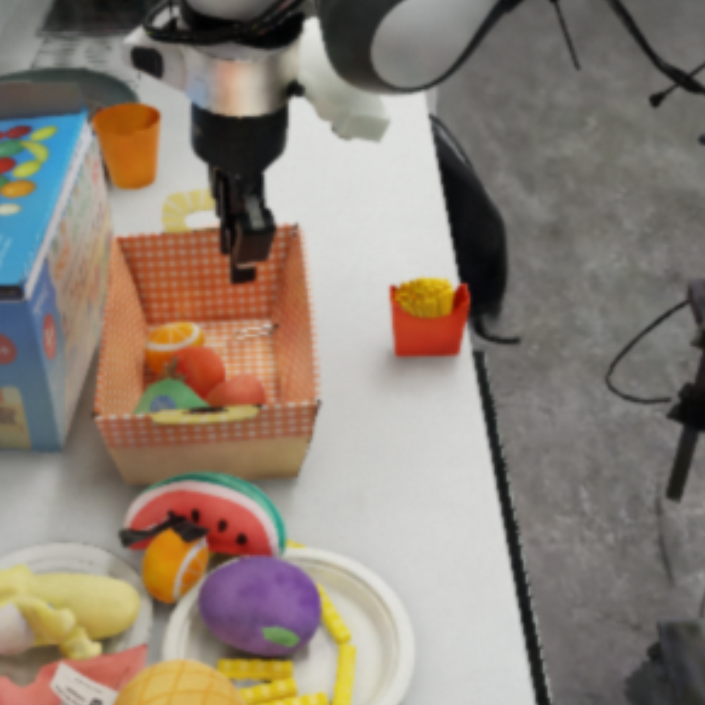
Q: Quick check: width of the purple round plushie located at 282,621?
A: 8.7 cm
